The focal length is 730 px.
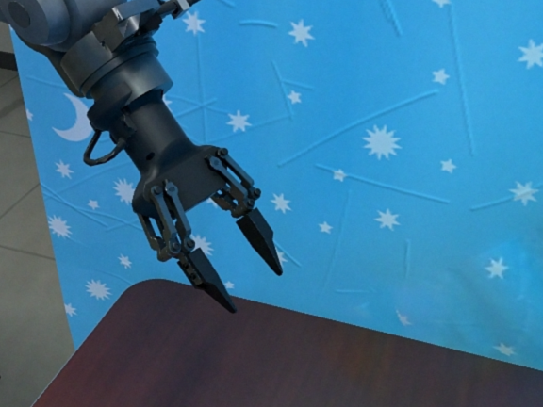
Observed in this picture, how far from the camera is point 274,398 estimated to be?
767mm

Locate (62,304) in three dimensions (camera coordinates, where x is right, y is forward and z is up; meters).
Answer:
(-0.567, 1.976, -0.275)

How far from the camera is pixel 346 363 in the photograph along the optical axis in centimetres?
80.9

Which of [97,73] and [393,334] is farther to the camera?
[393,334]

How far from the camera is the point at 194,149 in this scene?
0.60 metres

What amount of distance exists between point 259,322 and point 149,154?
34.5 centimetres

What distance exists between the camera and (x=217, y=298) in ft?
1.91

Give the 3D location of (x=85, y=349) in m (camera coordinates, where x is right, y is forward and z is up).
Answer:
(-0.211, 0.825, -0.165)

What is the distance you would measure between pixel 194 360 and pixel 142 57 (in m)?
0.37

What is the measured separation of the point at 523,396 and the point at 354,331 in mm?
197

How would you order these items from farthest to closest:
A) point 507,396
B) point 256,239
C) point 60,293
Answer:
1. point 60,293
2. point 507,396
3. point 256,239

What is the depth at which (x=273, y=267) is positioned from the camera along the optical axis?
62.3 cm

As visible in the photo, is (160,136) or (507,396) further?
(507,396)

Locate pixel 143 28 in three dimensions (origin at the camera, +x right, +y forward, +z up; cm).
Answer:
(-10.2, 58.3, 14.0)

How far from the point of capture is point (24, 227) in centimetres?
226.9

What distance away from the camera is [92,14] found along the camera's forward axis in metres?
0.57

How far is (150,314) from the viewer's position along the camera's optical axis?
87.3cm

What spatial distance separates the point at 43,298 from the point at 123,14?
1.60 metres

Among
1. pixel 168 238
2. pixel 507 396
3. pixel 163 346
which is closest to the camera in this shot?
pixel 168 238

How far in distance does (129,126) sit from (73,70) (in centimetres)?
6.3

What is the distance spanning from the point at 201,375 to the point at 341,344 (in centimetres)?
16.5

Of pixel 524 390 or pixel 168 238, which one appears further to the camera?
pixel 524 390

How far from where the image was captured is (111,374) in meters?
0.79
